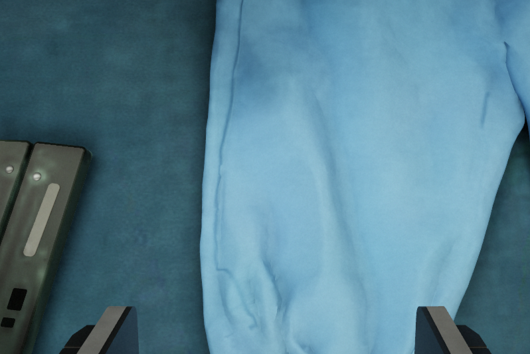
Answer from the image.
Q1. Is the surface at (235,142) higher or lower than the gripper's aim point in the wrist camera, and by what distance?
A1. Up: 0.017 metres.

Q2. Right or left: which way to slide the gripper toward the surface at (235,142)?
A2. Left.

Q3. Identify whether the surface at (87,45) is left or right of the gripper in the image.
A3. Left.

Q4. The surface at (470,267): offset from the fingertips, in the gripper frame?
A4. Right: 0.106 metres; down: 0.045 metres; forward: 0.149 metres.

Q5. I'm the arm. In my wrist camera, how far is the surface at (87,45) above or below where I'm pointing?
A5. Up: 0.075 metres.

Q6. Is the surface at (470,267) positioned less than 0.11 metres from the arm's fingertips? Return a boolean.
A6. False

